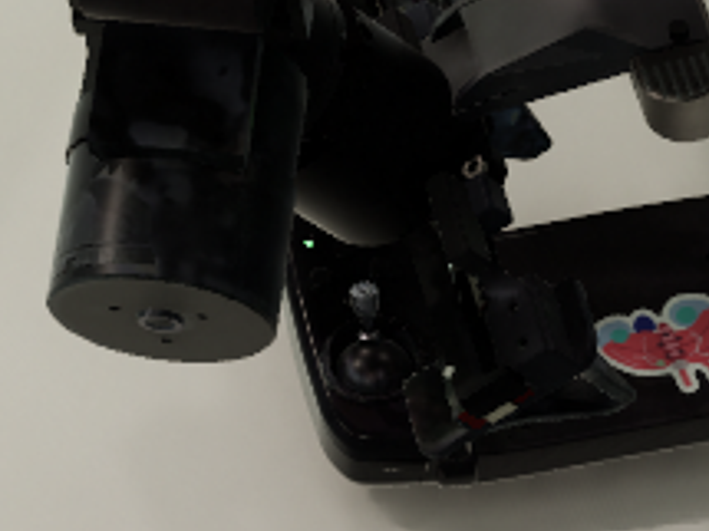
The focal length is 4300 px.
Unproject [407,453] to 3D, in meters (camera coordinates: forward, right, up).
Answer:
(1.285, 0.016, -0.056)

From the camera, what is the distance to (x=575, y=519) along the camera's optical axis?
51.52 inches

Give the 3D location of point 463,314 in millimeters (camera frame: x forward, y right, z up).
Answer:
(1192, 30, -14)

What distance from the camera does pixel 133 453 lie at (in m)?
1.327

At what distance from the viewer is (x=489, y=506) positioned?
1.312 m

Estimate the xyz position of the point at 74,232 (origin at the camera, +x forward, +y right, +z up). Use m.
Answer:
(1.121, -0.073, 0.009)

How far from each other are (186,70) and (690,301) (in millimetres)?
258

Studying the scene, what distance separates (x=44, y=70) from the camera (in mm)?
1421

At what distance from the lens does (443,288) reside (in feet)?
3.937

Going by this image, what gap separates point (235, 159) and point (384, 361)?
19.5cm

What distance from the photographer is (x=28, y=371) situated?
4.420 feet

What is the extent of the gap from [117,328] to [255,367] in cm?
20.8

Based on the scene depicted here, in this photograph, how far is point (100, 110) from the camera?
111.5cm

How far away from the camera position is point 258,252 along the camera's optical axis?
3.675ft

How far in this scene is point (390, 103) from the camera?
1.180 meters

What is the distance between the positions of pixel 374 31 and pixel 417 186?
0.151ft
